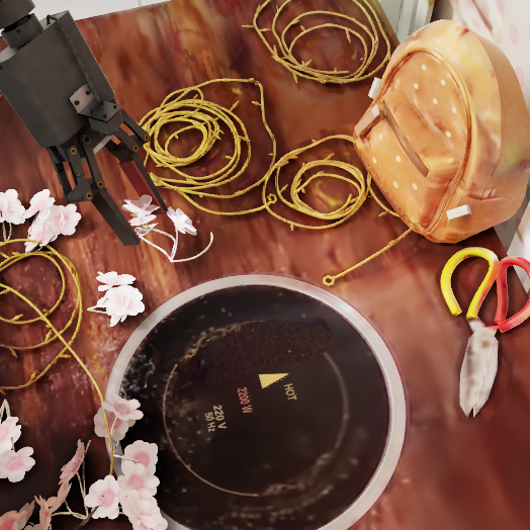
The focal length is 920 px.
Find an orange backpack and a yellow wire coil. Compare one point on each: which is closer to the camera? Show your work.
Orange backpack: at (428, 93), depth ≈ 96.5 cm
Yellow wire coil: at (292, 155), depth ≈ 110.4 cm
Depths: 96.5 < 110.4
Answer: orange backpack
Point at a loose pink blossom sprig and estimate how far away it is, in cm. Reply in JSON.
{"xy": [146, 207], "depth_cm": 98.7}
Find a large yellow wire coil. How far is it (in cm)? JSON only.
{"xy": [238, 147], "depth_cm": 111.1}
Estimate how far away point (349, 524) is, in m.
0.90
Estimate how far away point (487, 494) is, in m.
0.92
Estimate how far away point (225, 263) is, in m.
1.04
